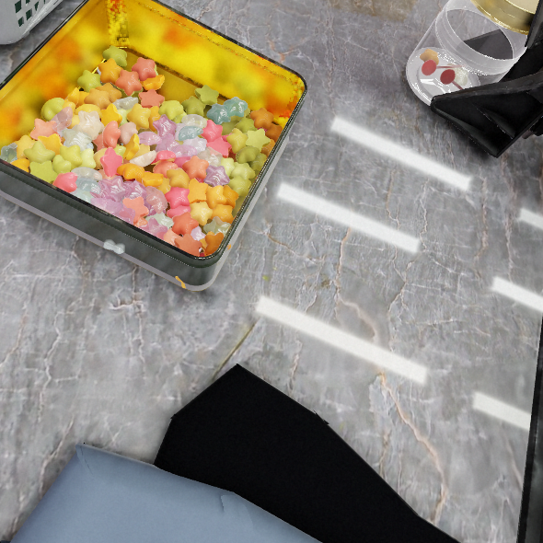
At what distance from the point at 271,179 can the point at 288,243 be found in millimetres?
59

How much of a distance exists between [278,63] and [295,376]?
228 millimetres

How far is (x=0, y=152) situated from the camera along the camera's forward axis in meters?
0.250

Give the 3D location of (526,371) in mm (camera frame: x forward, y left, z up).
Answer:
(312, -201, -80)

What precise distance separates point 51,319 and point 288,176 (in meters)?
0.212

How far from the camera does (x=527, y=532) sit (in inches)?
10.76

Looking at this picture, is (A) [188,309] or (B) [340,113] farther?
(B) [340,113]

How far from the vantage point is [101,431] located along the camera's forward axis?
0.220 metres

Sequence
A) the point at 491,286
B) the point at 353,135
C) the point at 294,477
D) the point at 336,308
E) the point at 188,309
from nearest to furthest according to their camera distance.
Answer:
the point at 294,477, the point at 188,309, the point at 336,308, the point at 491,286, the point at 353,135

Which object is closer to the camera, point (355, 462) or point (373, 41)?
point (355, 462)

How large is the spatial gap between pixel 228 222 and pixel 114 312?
10.6cm

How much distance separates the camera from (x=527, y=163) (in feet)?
1.315

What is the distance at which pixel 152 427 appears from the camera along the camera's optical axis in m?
0.228

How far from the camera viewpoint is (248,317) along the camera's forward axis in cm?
27.0

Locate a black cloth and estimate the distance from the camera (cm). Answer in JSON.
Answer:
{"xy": [284, 464], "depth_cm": 22.5}

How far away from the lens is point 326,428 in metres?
0.239

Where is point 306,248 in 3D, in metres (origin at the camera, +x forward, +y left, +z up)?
(0.303, -0.026, 0.018)

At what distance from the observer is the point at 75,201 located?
0.700 ft
